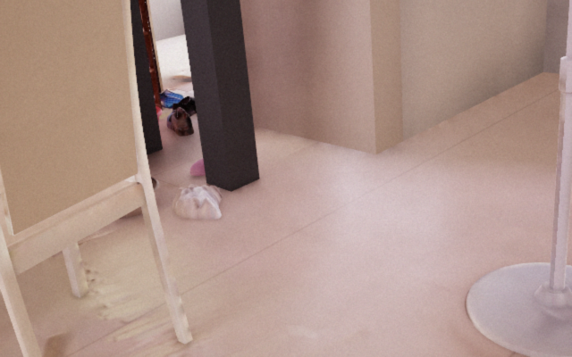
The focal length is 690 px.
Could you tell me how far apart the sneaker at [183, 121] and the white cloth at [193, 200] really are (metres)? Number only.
0.87
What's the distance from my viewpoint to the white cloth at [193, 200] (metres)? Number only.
2.29
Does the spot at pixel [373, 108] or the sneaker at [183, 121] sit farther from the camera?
sneaker at [183, 121]
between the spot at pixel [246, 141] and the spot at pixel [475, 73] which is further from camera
spot at pixel [475, 73]
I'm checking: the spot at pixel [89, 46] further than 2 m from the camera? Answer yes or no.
No.
